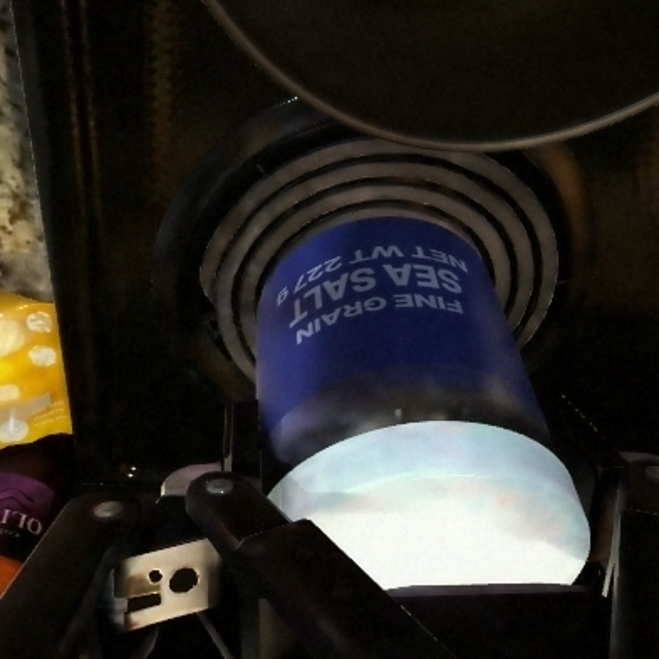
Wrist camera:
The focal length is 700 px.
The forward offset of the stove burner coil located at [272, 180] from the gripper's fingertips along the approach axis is 18 cm.
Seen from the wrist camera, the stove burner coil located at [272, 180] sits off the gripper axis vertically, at 4 cm up.
